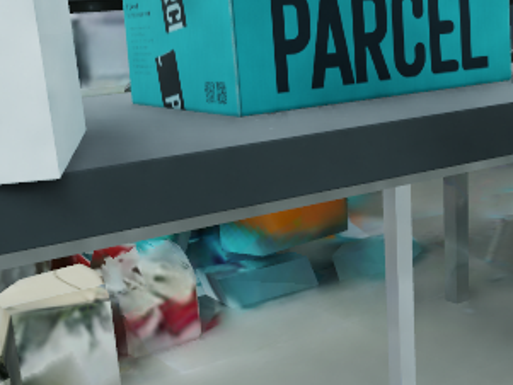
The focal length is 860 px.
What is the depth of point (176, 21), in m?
0.993
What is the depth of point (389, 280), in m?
1.711
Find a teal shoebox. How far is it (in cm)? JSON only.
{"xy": [266, 12], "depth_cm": 90.4}
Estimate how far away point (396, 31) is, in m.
0.997
